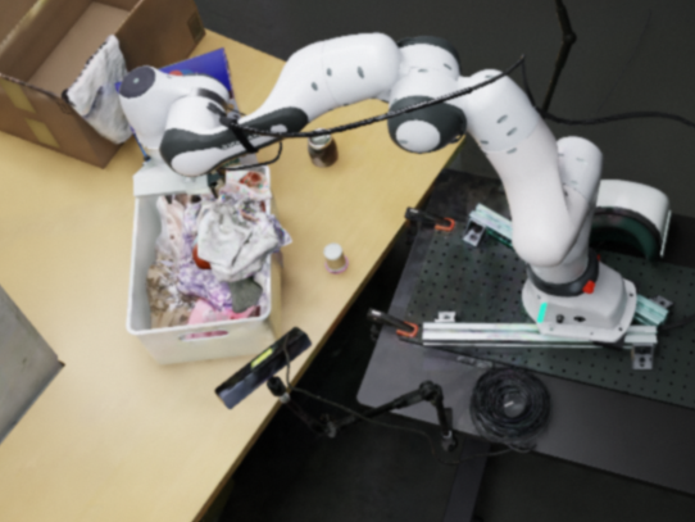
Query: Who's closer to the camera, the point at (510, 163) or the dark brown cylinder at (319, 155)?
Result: the point at (510, 163)
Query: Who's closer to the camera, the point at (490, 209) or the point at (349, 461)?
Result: the point at (490, 209)
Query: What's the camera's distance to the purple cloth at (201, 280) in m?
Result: 2.25 m
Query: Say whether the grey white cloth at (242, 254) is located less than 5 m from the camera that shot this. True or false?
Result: true
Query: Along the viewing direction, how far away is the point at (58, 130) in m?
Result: 2.58 m
